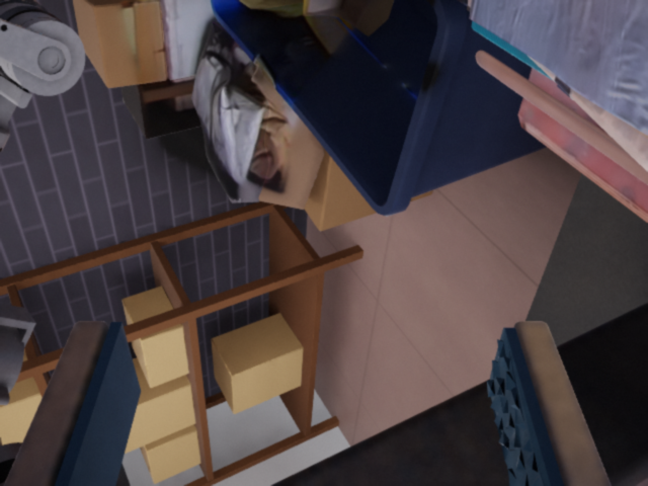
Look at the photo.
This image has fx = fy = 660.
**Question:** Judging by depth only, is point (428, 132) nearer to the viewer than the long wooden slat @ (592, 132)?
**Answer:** No.

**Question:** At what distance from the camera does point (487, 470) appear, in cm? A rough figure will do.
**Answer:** 54

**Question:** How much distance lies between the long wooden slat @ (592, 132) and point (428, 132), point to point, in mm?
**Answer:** 503

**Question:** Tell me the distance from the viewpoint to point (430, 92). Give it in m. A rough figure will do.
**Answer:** 0.91

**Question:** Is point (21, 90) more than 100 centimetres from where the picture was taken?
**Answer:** No.

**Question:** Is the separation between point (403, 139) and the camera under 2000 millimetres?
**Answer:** Yes.

